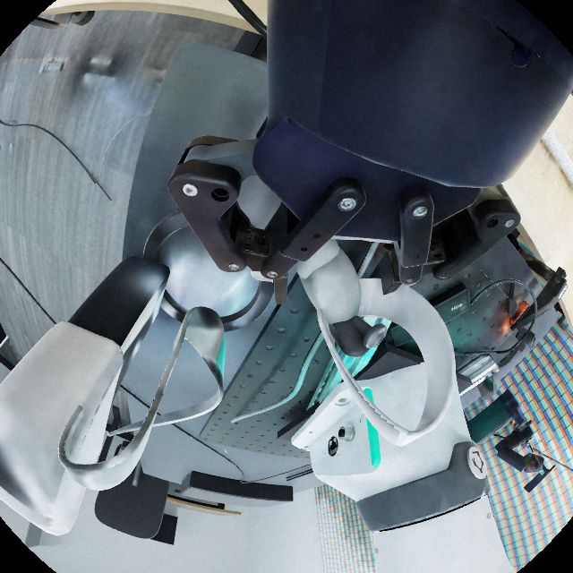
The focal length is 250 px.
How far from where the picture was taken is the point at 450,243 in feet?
0.38

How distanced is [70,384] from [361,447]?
0.727 ft

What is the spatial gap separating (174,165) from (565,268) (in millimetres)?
483

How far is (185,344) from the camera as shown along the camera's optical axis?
0.25 m

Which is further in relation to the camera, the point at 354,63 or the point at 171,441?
the point at 171,441

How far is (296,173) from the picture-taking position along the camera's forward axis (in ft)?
0.23

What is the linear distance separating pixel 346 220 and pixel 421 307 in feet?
0.24

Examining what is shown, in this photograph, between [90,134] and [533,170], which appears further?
[90,134]

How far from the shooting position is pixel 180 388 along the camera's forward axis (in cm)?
29.5

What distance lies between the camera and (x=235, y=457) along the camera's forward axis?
1.507 ft

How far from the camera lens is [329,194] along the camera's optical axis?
0.238 ft

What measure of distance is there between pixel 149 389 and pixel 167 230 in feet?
0.83

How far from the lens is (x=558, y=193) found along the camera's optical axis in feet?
0.49

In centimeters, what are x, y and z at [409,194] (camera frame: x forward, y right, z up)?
(7.1, 4.0, 3.0)

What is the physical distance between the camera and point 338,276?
0.472 ft

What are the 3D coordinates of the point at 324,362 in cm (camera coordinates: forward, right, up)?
(24.7, 3.9, -7.7)

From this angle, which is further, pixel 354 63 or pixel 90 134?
pixel 90 134

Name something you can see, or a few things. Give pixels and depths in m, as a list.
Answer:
- white curved band (343, 308): 0.142 m
